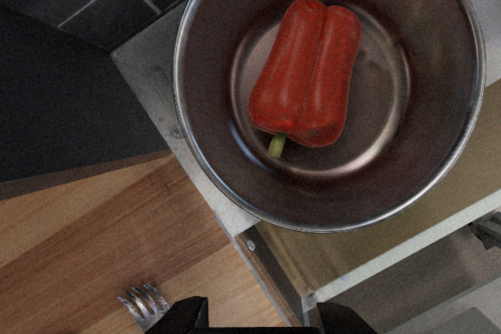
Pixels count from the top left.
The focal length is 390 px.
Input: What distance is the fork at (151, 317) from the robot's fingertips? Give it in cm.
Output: 12.2
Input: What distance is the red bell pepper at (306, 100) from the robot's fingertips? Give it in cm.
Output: 8.9
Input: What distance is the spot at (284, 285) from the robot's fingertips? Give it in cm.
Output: 14.5
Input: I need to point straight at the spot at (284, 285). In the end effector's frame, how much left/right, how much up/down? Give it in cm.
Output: right: 1.2, then down: 4.5
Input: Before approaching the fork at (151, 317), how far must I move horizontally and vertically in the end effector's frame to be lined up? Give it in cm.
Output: left: 7.2, then down: 4.4
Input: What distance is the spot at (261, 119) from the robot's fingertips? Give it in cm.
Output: 8.2
